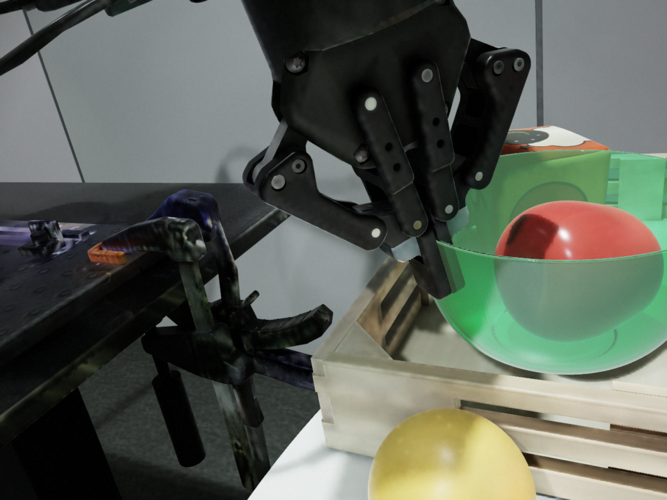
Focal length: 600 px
[request] distance from camera to point (x=14, y=287) (mm)? Reply in plain English.
[reply] Point (x=14, y=287) sits 429 mm from the camera.
[request] Does point (x=150, y=211) appear deeper in the image than point (x=225, y=161)? Answer yes or no.
[reply] no
[request] Work out how far point (x=236, y=194) is from point (x=287, y=475). Use mm. Reply in plain English.
[reply] Straight-line distance, point (x=236, y=194) to point (x=287, y=475): 368 mm.
